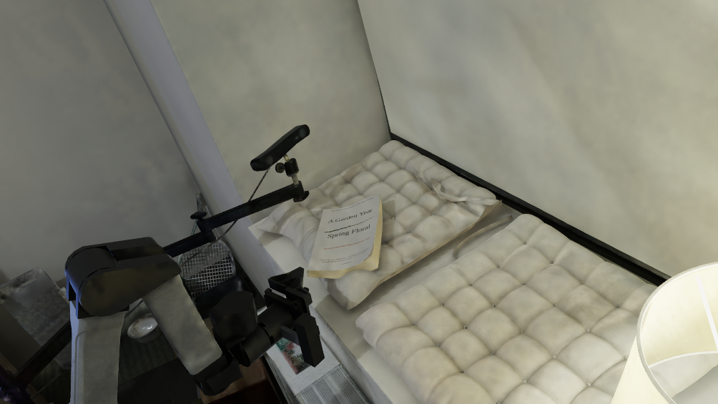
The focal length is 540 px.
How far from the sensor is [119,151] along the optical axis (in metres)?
2.157

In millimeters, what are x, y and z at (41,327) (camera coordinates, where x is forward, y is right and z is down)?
(2126, -1259, 500)

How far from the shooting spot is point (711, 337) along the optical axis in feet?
1.917

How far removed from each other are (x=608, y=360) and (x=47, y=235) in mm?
2111

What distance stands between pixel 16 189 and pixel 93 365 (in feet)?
5.342

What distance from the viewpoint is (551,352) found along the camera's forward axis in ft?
2.667

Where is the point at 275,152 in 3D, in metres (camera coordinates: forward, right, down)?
(1.138, -0.177, -0.105)

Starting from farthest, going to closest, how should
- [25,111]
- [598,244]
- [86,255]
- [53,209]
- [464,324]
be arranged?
[53,209], [25,111], [598,244], [464,324], [86,255]

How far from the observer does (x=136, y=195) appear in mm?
2262

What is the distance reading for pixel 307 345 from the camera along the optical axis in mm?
876

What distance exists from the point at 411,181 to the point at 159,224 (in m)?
1.505

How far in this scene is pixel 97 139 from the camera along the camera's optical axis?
82.55 inches

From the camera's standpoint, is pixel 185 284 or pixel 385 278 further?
pixel 185 284

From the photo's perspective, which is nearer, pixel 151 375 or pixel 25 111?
pixel 151 375

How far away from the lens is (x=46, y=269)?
7.180 feet

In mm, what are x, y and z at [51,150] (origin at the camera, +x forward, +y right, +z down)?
(2028, -1167, -195)

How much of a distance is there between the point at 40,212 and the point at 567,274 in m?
1.990

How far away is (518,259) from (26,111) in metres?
1.830

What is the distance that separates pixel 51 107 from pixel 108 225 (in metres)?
0.532

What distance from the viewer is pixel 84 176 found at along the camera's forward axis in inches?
83.62

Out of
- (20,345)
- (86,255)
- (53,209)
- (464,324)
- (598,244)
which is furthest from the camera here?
(20,345)

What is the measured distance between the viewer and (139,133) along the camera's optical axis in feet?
7.115

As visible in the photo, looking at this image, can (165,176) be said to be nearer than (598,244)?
No
